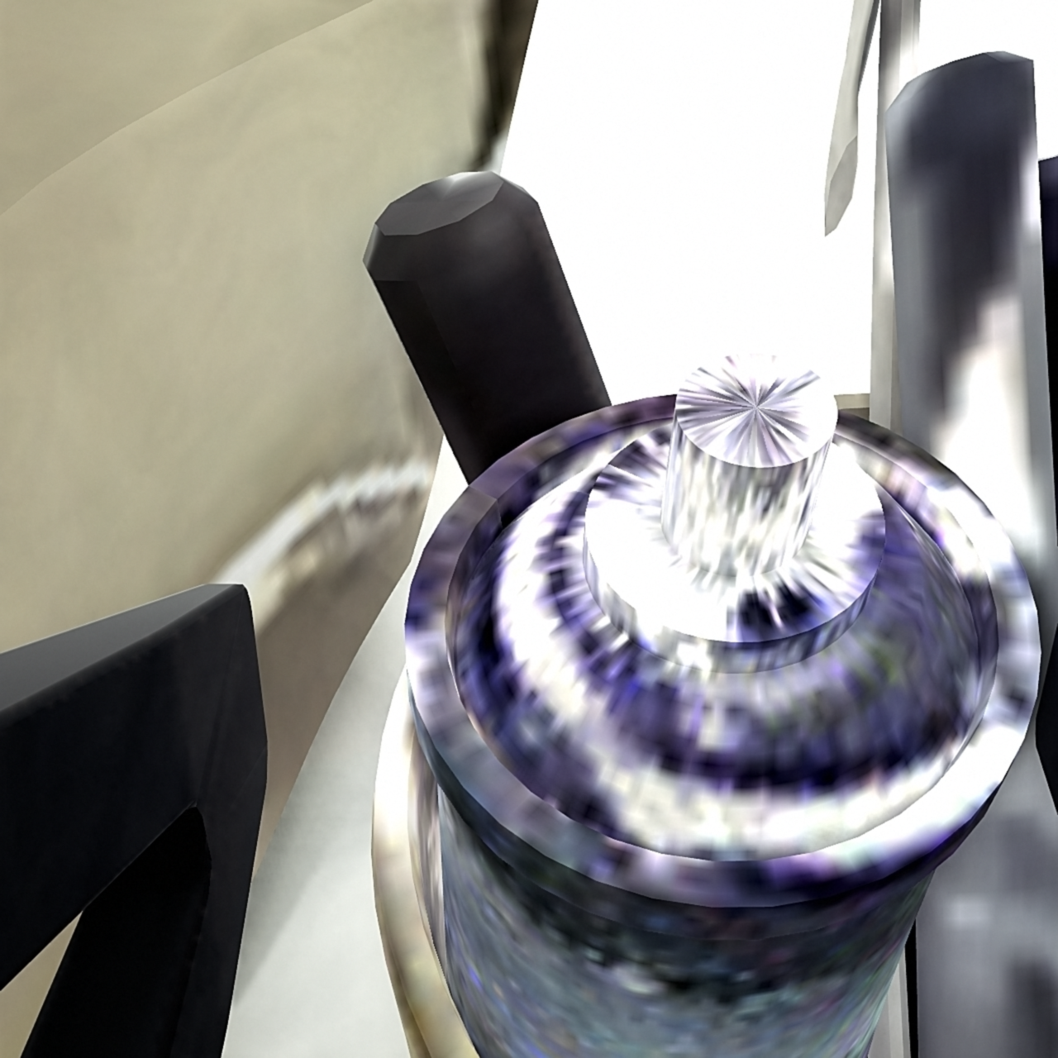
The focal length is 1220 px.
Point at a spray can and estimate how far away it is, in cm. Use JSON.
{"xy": [743, 626], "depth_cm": 6.6}
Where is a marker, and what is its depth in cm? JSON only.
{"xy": [479, 288], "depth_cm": 8.3}
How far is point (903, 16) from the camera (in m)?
0.12
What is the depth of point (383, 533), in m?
0.18
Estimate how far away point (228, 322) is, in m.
0.14
